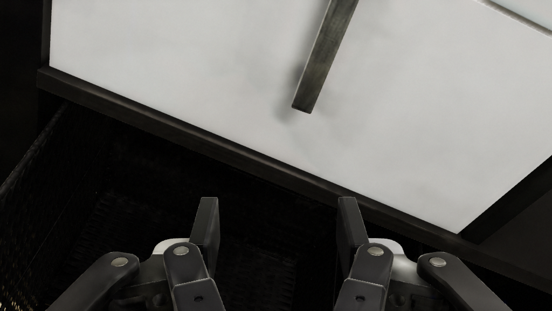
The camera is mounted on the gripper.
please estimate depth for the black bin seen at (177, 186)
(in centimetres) 65.1 centimetres
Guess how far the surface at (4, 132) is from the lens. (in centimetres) 37.8 centimetres
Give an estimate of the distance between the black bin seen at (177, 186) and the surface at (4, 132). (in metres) 0.291 metres
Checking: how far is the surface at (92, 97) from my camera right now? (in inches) 13.1 inches
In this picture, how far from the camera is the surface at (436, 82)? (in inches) 11.3 inches
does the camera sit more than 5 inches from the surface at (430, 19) yes
